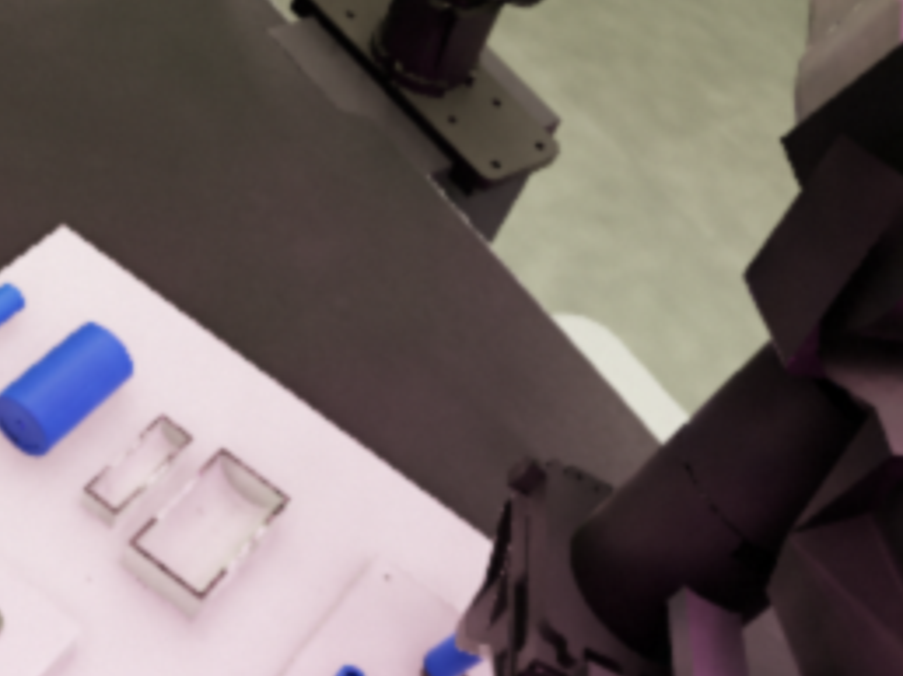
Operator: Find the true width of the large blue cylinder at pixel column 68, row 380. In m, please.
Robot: My estimate is 0.032 m.
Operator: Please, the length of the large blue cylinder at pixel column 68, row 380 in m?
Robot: It's about 0.065 m long.
